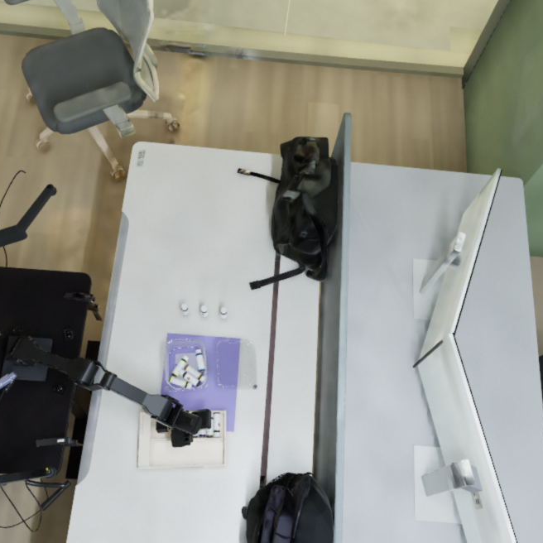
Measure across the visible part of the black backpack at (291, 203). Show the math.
Actual size: about 48.5 cm
Edge pixels: (285, 142), (298, 273)
Apparent size = sqrt((298 - 285)^2 + (273 - 142)^2) = 132 px
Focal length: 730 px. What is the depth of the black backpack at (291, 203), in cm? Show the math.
Distance from the camera = focal length * actual size / apparent size = 730 * 48.5 / 132 = 268.2 cm
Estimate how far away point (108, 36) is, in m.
3.44
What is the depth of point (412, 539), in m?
2.38
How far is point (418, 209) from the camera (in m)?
2.88
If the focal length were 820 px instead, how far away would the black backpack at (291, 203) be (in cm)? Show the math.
Distance from the camera = focal length * actual size / apparent size = 820 * 48.5 / 132 = 301.3 cm
